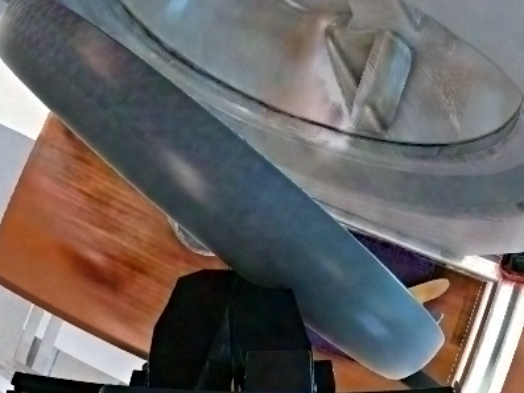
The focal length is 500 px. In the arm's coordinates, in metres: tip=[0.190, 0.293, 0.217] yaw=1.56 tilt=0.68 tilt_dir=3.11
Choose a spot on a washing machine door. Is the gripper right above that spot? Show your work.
Washing machine door: at (38, 32)
Going straight down, the gripper lands at: (250, 275)
Offset right in the picture ~ -0.057 m
Offset up in the picture ~ 0.070 m
Picture right, in the arm's axes = (cos(yaw), sin(yaw)) = (cos(1.56), sin(1.56)) = (0.011, 1.000)
Picture up, in the arm's axes = (-sin(yaw), cos(yaw)) = (-1.000, 0.011)
Move = offset right * picture right + offset up * picture up = -0.057 * (0.011, 1.000) + 0.070 * (-1.000, 0.011) = (-0.071, -0.056) m
New position = tip + move = (0.190, 0.293) + (-0.071, -0.056) = (0.119, 0.237) m
Distance to move = sqrt((-0.071)**2 + (-0.056)**2) = 0.090 m
Lined up (within 0.02 m)? 0.090 >= 0.02, so no
